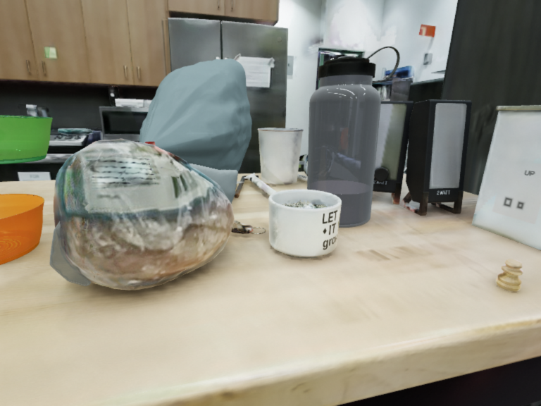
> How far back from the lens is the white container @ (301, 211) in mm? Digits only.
287
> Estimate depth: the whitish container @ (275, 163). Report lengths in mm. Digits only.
605
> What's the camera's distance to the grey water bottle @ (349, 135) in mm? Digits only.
355
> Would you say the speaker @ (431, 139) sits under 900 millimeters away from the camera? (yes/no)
Yes
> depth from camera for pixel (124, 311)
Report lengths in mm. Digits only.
222
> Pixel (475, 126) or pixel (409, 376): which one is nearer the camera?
pixel (409, 376)
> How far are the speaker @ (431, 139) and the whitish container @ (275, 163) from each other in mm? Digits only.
288
